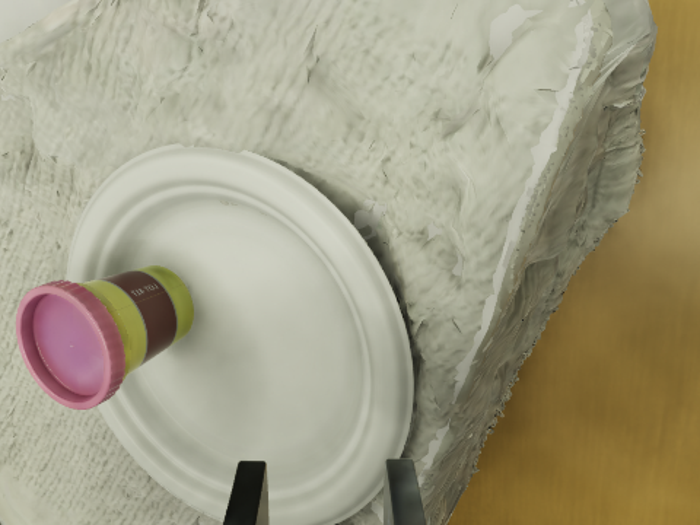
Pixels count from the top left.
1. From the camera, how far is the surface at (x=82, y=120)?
23.1 cm.
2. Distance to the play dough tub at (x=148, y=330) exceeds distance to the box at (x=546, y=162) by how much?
4.6 cm.
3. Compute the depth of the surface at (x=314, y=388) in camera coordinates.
22.7 cm.
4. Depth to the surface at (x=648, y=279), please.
30.9 cm.
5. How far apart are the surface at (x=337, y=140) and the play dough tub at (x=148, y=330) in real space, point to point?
10.6 cm.
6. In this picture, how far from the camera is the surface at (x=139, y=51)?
20.5 cm.
